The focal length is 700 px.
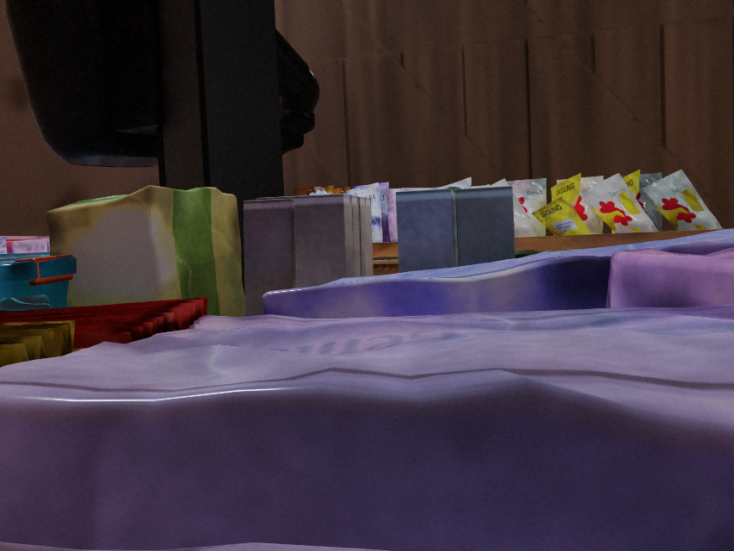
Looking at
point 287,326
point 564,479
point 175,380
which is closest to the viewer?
point 564,479

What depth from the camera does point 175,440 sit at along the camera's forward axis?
0.100 metres

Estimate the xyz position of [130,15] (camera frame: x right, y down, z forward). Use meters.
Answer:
(-0.299, -0.328, 0.885)

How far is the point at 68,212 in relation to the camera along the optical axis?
458mm

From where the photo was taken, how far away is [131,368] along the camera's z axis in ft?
0.450

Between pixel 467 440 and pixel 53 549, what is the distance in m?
0.057

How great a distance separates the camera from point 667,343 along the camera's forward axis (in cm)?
12.3

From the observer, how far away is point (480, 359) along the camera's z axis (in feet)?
0.369

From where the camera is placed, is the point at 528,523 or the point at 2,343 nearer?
the point at 528,523

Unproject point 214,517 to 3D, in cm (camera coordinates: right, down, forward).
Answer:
(-2.2, 3.5, 10.1)

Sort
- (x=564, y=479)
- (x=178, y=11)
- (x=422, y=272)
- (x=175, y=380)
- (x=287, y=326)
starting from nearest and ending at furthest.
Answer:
(x=564, y=479) → (x=175, y=380) → (x=287, y=326) → (x=422, y=272) → (x=178, y=11)

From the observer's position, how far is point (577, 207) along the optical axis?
1769mm

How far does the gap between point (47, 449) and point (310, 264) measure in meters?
0.329

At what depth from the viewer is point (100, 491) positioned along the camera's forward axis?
10.2 cm

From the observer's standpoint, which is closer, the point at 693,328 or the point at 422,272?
the point at 693,328

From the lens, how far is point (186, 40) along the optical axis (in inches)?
33.74

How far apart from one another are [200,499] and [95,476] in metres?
0.016

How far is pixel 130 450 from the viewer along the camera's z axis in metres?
0.101

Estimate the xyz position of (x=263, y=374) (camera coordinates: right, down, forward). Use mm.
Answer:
(-17, 17, 117)

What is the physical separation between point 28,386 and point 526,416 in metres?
0.076

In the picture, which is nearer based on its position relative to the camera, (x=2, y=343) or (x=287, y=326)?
(x=2, y=343)

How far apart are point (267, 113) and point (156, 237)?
53.9cm

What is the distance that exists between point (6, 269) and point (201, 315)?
177 mm
